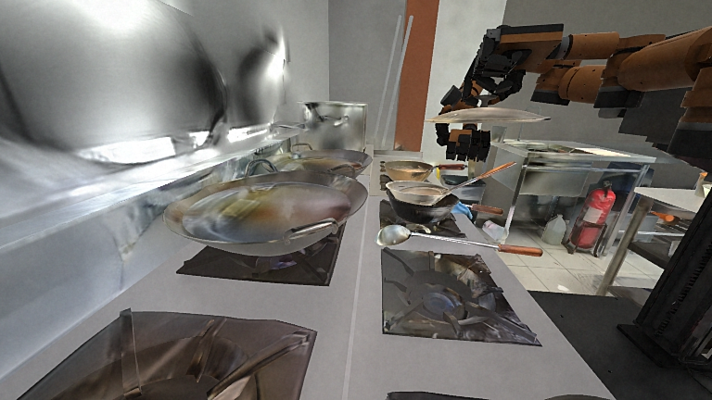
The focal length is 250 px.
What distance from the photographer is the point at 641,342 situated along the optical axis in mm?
918

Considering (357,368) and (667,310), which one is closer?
(357,368)

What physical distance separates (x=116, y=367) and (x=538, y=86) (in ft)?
4.94

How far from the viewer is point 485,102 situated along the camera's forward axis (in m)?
0.64

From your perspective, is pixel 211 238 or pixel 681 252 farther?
pixel 681 252

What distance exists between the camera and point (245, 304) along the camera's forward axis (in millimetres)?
420

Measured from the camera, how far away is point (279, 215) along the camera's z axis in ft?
1.73

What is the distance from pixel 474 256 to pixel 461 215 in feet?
1.11

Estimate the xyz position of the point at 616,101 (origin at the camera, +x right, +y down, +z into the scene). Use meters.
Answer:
(0.570, -0.216, 0.546)

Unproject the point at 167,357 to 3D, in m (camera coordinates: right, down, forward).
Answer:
(-0.249, 0.209, 0.329)

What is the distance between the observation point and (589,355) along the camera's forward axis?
0.88 meters

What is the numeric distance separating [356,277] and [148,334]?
32.5cm

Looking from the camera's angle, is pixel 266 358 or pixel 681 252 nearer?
pixel 266 358

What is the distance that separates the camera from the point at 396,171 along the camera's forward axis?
1.31 metres

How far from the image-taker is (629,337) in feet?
3.09

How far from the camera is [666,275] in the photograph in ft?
2.86

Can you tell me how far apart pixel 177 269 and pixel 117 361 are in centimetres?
20.8
